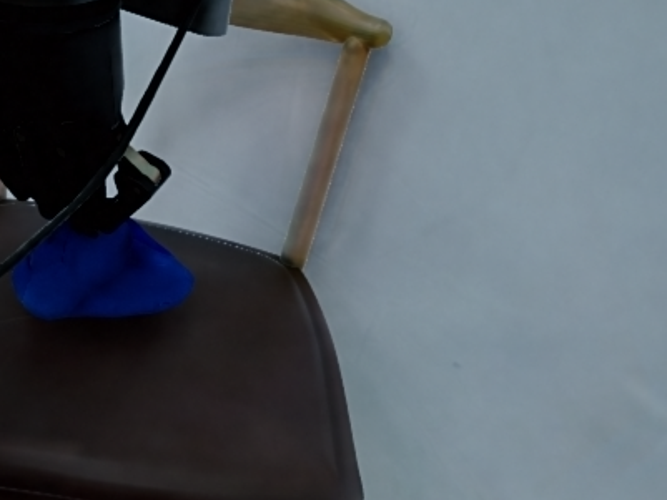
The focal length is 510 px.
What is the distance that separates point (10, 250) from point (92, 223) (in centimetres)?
16.9

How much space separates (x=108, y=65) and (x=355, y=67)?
298mm

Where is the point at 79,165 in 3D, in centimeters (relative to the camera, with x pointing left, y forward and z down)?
(14.6, 27.0, -4.8)

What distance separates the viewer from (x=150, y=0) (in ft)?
0.895

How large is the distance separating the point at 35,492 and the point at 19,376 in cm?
8.3

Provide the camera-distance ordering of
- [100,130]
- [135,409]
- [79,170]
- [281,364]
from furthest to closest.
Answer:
1. [281,364]
2. [135,409]
3. [79,170]
4. [100,130]

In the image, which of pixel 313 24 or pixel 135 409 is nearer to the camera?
pixel 135 409

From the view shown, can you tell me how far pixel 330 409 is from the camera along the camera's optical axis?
1.261ft

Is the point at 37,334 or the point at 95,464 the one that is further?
the point at 37,334

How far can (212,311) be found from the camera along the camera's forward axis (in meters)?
0.426

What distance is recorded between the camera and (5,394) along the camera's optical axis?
0.931 ft

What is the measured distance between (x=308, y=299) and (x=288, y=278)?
3.2 cm

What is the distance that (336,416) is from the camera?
38.2cm

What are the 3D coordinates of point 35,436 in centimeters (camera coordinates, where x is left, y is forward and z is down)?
(17.1, 26.6, 10.7)

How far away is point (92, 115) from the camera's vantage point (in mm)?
240

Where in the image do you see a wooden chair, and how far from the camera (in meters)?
(265, 450), 0.316 meters

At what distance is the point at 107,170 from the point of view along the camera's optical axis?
0.246 m

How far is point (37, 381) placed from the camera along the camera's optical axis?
30.0 cm
